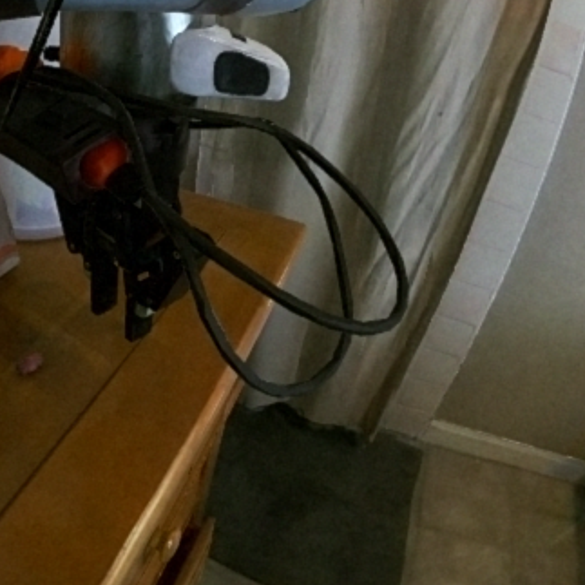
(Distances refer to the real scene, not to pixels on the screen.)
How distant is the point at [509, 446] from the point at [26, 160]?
1705 mm
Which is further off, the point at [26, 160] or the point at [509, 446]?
The more distant is the point at [509, 446].
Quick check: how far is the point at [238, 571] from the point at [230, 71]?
1200 mm or so.
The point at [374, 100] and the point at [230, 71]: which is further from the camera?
The farther one is the point at [374, 100].
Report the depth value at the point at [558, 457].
Looks like 1596 mm.
